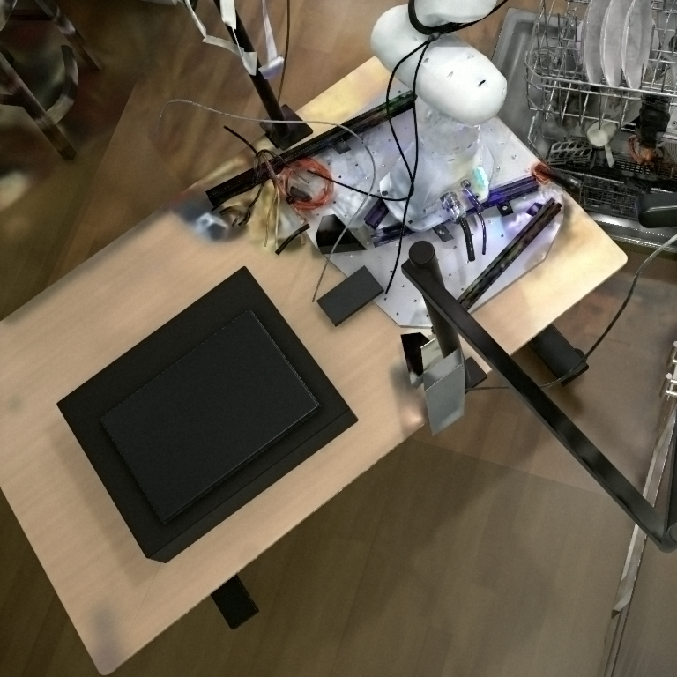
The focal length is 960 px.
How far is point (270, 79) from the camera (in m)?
2.931
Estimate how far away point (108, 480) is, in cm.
173.7
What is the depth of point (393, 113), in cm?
194.6
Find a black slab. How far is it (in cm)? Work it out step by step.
Position in the image: (166, 427)
Edges: (131, 472), (285, 358)
Span in the image = √((285 − 131)² + (472 − 358)²) = 192 px
Physical span ≈ 34.0 cm
Depth = focal length × physical span / span in the image = 960 × 34.0 / 192 = 170.0 cm
